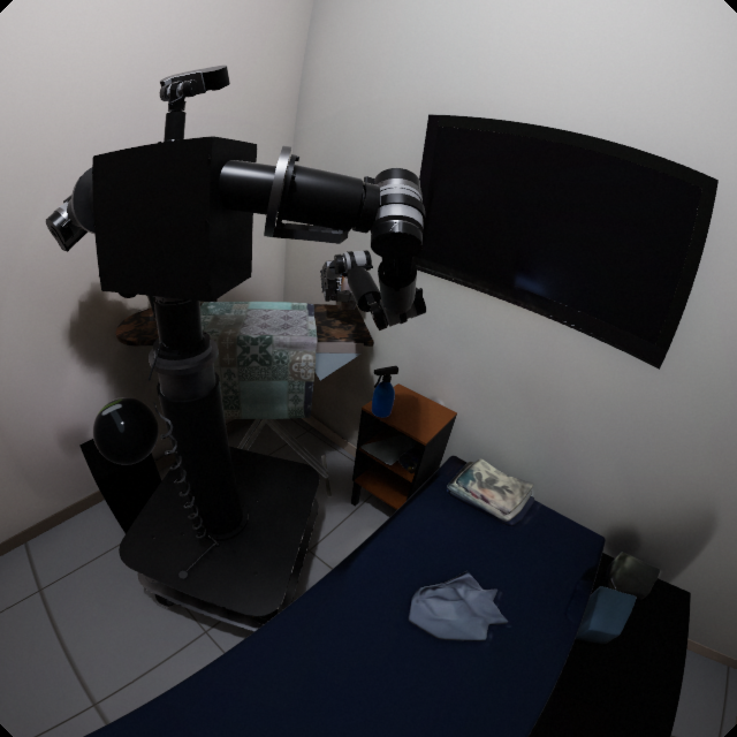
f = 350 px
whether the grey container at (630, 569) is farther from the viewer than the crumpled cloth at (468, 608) Yep.
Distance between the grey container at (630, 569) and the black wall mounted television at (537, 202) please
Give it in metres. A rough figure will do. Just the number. 1.33
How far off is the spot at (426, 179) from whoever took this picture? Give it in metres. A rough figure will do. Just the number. 1.13
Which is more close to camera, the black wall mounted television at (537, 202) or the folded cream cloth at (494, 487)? black wall mounted television
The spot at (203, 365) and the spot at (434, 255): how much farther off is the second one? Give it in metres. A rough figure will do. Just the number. 0.54
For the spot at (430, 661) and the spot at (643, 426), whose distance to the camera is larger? spot at (643, 426)
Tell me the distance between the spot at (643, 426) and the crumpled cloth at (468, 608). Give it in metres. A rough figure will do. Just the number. 0.78
